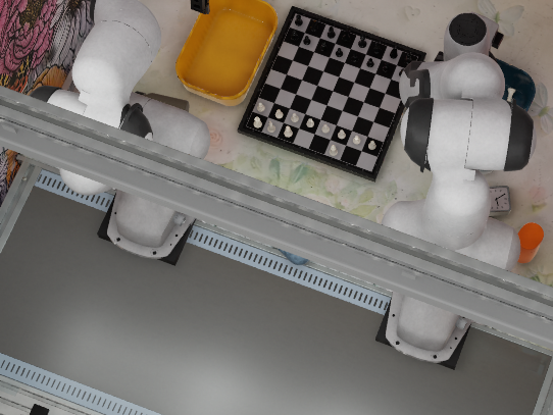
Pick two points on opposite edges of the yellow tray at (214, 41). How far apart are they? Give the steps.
Physical span: about 16.9 cm
Opposite edges: (191, 29), (262, 62)
Apparent span = sqrt((262 - 191)^2 + (62 - 29)^2) = 78 px
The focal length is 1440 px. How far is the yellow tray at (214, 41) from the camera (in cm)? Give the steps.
Depth = focal length * physical span / apparent span = 1440 * 16.9 / 78 = 312.0 cm
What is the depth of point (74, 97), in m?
2.318
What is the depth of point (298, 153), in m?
3.033
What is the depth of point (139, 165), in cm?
196.6
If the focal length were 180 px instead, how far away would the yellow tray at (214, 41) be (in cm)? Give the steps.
Depth = focal length * physical span / apparent span = 180 * 16.9 / 78 = 39.0 cm
